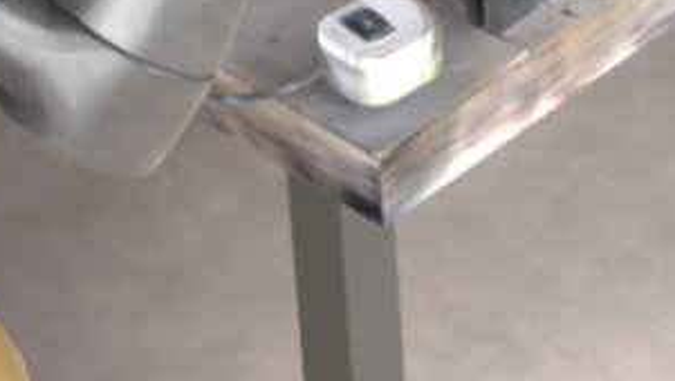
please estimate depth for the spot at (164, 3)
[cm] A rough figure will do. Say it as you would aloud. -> Two hundred two centimetres
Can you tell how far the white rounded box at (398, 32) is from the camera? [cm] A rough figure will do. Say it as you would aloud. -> Two hundred forty-one centimetres
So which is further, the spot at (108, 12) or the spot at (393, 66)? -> The spot at (393, 66)
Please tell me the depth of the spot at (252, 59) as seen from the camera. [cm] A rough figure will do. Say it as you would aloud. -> Two hundred forty-six centimetres
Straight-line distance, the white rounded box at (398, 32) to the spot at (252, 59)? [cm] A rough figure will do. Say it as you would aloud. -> Nine centimetres
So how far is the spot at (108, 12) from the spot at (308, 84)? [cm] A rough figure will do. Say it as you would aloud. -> Forty-three centimetres
